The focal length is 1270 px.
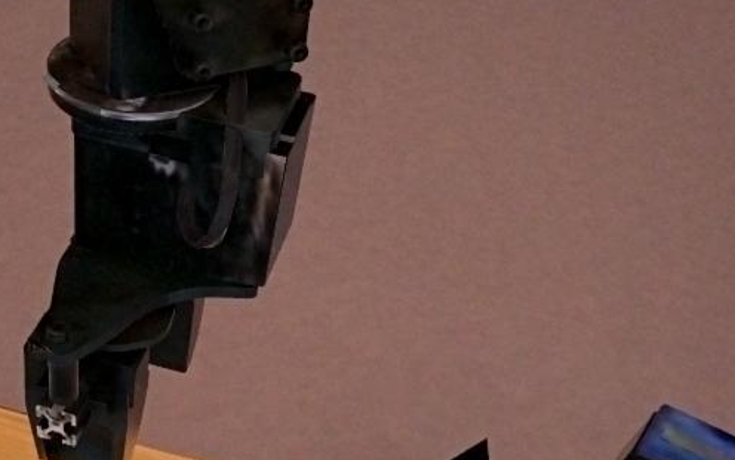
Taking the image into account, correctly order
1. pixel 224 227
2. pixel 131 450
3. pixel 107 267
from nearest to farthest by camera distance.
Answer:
pixel 224 227, pixel 107 267, pixel 131 450

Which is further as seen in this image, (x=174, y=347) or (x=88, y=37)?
(x=174, y=347)

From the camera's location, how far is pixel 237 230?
0.957 ft

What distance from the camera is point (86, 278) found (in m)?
0.296

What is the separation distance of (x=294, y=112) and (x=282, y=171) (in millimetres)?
17

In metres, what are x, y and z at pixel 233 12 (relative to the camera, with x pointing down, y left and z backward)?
(-0.045, 0.028, -0.265)

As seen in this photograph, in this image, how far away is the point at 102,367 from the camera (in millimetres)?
297

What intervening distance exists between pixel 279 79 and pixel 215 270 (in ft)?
0.157

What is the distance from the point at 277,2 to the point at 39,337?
9.0 centimetres

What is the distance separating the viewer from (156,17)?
264 millimetres

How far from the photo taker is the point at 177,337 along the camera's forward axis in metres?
0.360

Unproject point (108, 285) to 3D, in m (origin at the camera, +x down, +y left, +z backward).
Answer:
(0.013, 0.061, -0.295)

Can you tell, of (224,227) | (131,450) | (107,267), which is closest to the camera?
(224,227)

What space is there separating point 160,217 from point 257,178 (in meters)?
0.028

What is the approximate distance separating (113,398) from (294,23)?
9.9 centimetres

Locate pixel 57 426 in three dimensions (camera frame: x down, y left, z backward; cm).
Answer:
(4.6, 7.2, -28.9)

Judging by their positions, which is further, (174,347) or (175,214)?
(174,347)

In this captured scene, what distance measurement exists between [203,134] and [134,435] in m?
0.090

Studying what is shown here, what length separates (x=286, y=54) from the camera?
0.278m

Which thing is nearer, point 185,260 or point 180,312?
point 185,260

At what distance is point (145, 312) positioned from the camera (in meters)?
0.293

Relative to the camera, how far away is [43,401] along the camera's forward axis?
28.8cm

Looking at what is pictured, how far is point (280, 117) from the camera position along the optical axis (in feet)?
0.917
